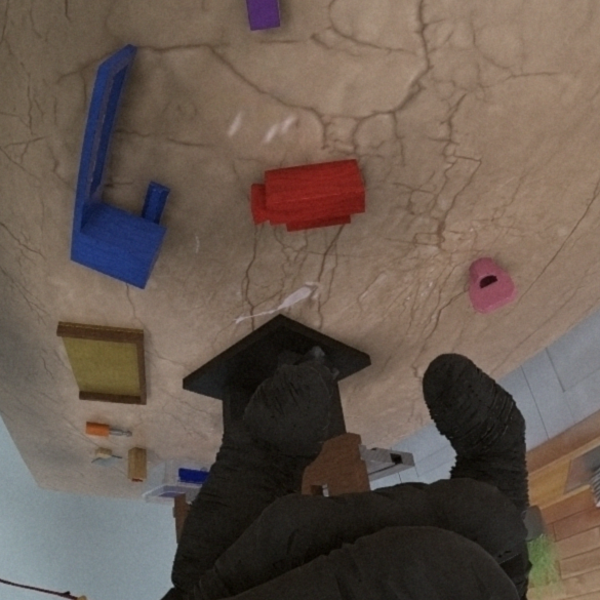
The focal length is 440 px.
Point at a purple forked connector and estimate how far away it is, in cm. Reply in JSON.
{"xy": [257, 4], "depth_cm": 16.3}
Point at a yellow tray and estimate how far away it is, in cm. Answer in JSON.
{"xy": [96, 349], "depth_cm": 37.8}
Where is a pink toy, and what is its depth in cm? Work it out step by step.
Location: (497, 285)
Edge pixels: (476, 260), (499, 307)
Size in pixels = sqrt((499 - 476)**2 + (307 - 260)**2) = 52 px
Physical size ~ 4.6 cm
Distance from the camera = focal length * physical size / size in pixels = 440 * 4.6 / 52 = 38.9 cm
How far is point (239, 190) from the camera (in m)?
0.275
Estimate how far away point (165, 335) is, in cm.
38.9
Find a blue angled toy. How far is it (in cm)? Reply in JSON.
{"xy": [135, 245], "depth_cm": 24.9}
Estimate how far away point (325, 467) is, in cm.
30.5
